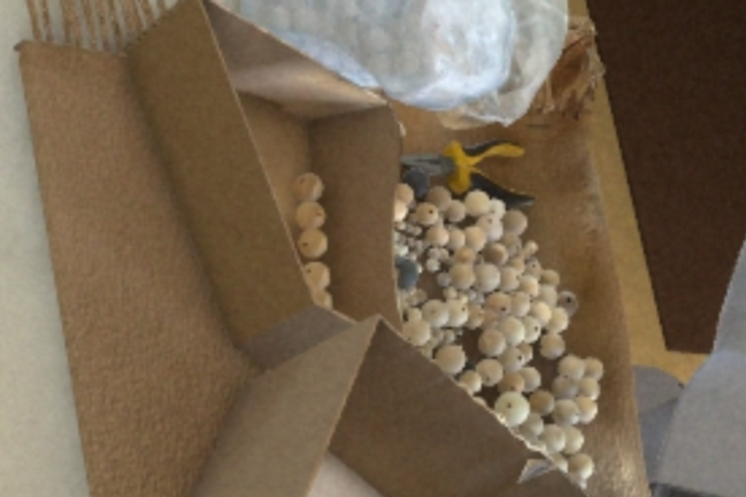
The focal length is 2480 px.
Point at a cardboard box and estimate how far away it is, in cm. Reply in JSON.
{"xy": [236, 128], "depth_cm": 196.0}
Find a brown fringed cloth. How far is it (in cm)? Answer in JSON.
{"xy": [120, 290], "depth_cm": 194.9}
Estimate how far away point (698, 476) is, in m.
1.821
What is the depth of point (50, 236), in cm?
191.9
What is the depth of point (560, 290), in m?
2.309
